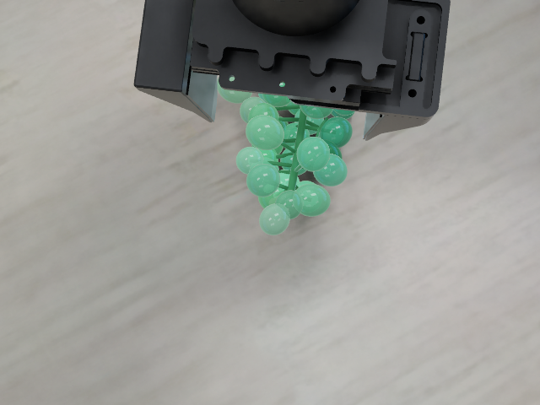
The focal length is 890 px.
How far from the camera would you say the point at x=14, y=84 is?
Answer:
20.1 inches
Which one is farther, camera-wise: the point at x=323, y=41 or the point at x=472, y=49?
Answer:
The point at x=472, y=49
whats closer to the camera the point at x=369, y=213 or the point at x=159, y=16
Answer:
The point at x=159, y=16
